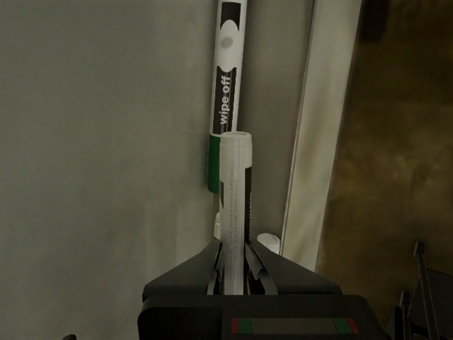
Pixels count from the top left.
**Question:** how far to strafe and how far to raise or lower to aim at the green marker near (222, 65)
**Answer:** Left: 0.01 metres and up: 0.10 metres.

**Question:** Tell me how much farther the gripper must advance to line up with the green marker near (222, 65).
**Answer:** 0.04 metres.

